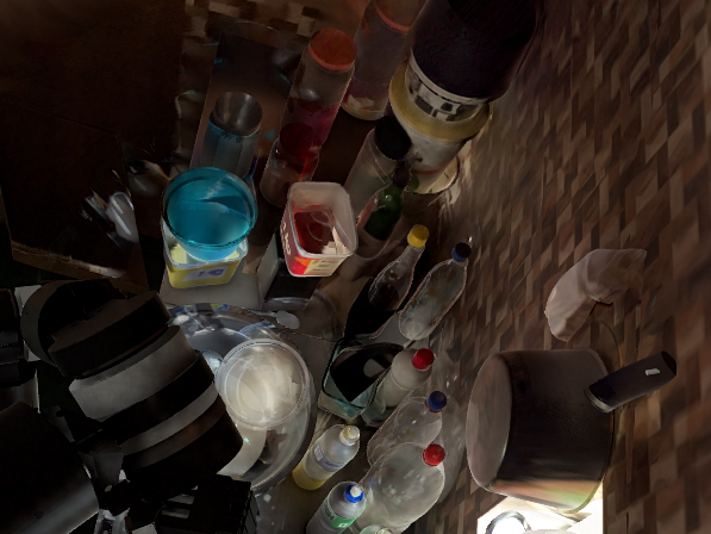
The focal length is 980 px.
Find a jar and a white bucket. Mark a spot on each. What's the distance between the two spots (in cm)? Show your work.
Jar: at (319, 99), depth ≈ 189.5 cm
White bucket: at (431, 135), depth ≈ 177.4 cm
Gap in the image plane ≈ 23.4 cm
Depth gap = 189.5 - 177.4 = 12.1 cm
Distance = √(gap in the image plane² + depth gap²) = √(23.4² + 12.1²) = 26.3 cm
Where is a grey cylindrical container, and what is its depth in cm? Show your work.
Position in the image: (236, 115)
Edge pixels: (207, 124), (258, 140)
Apparent size = √((258 - 207)² + (140 - 124)²) = 53 px
True size ≈ 9.8 cm
Distance from the camera = focal length · true size / apparent size = 980 · 9.8 / 53 = 181.2 cm
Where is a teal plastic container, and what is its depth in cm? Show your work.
Position in the image: (200, 207)
Edge pixels: (189, 169), (232, 252)
Apparent size = √((232 - 189)² + (252 - 169)²) = 93 px
True size ≈ 16.2 cm
Distance from the camera = focal length · true size / apparent size = 980 · 16.2 / 93 = 170.7 cm
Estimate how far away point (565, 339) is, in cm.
123.0
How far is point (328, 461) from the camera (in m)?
1.571
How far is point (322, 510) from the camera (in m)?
1.564
